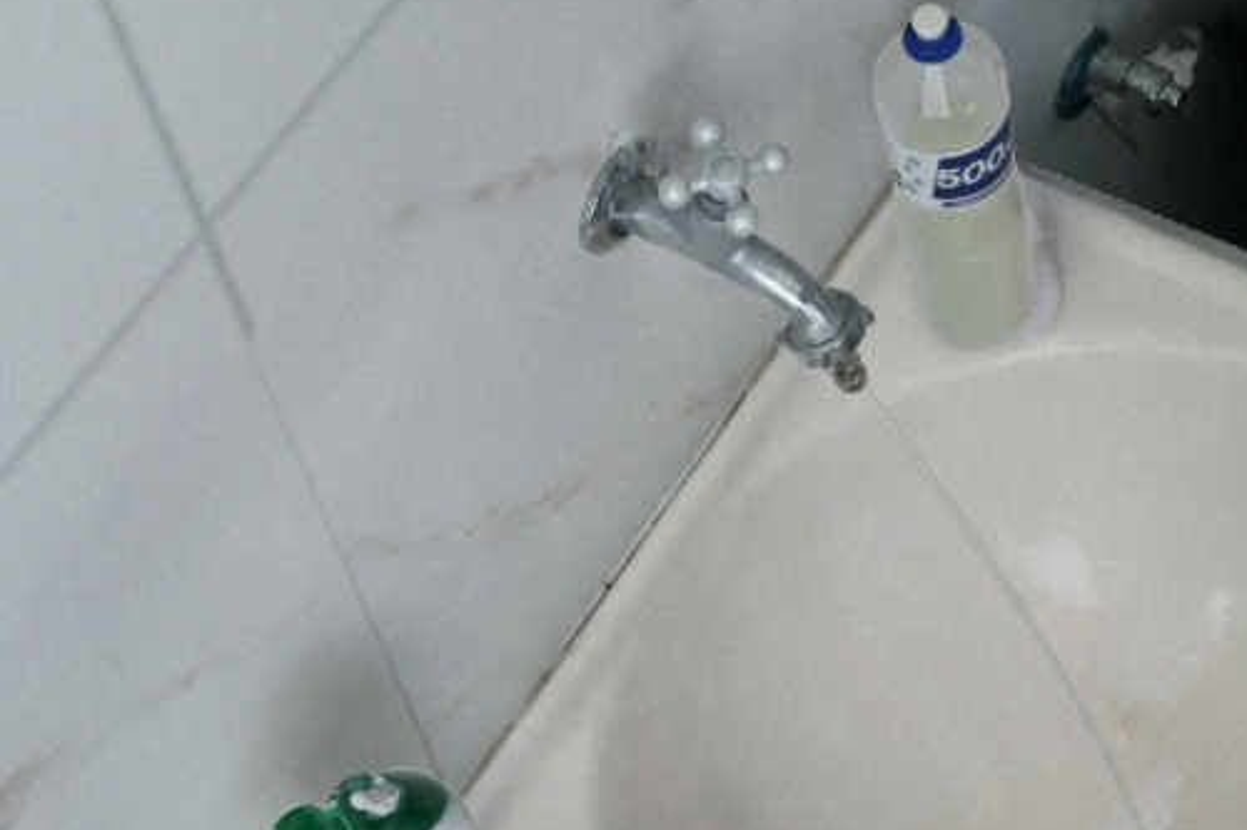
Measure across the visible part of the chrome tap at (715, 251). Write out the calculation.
Actual span: about 12.4 cm
Edge pixels: (591, 184), (865, 333)
Span in pixels = sqrt((865 - 591)^2 + (333 - 184)^2) = 312 px
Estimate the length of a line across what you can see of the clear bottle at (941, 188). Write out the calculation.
Actual span: about 5.8 cm
Edge pixels: (893, 197), (1019, 176)
Span in pixels = sqrt((1019 - 893)^2 + (197 - 176)^2) = 128 px
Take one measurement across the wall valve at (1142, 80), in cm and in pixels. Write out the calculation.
Actual span: about 7.1 cm
Edge pixels: (1074, 32), (1181, 108)
Span in pixels = sqrt((1181 - 1074)^2 + (108 - 32)^2) = 131 px
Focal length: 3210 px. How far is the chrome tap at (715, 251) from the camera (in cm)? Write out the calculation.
Distance = focal length * actual span / span in pixels = 3210 * 12.4 / 312 = 127.6 cm
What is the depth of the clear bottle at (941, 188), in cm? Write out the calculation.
Distance = focal length * actual span / span in pixels = 3210 * 5.8 / 128 = 145.5 cm
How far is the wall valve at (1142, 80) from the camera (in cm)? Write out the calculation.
Distance = focal length * actual span / span in pixels = 3210 * 7.1 / 131 = 174.0 cm
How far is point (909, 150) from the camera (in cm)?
140.7
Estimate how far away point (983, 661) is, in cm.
159.1
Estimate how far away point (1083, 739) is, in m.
1.59
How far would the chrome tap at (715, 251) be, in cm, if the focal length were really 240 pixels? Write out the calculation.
Distance = focal length * actual span / span in pixels = 240 * 12.4 / 312 = 9.5 cm
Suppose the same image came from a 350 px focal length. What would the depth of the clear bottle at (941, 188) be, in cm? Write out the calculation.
Distance = focal length * actual span / span in pixels = 350 * 5.8 / 128 = 15.9 cm
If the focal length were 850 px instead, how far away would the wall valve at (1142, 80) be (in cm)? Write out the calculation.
Distance = focal length * actual span / span in pixels = 850 * 7.1 / 131 = 46.1 cm
